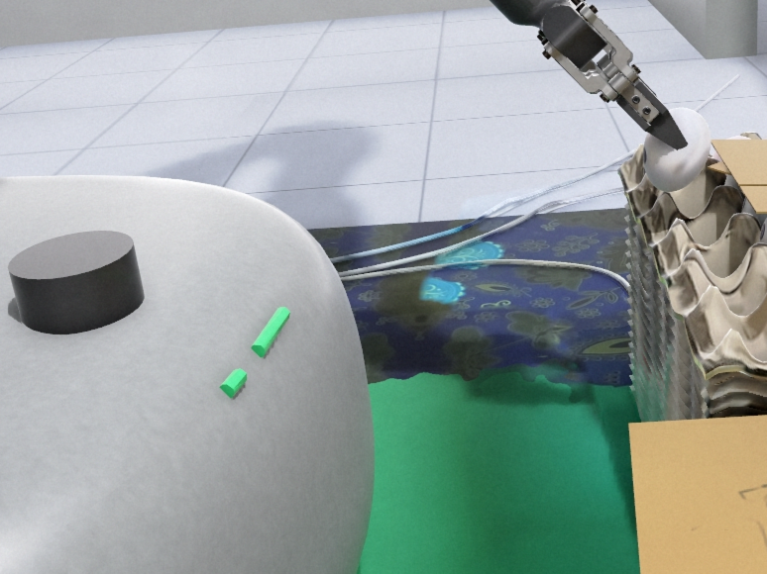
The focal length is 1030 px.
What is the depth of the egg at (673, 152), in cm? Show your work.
Actual size ≈ 5.4 cm
Opposite edges: (649, 179), (704, 120)
Size in the image = √((704 - 649)² + (179 - 120)²) = 81 px
Depth = focal length × actual size / size in the image = 1030 × 5.4 / 81 = 68.7 cm
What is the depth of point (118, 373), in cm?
46.2
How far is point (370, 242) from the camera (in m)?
1.26
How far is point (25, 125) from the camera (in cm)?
199.7
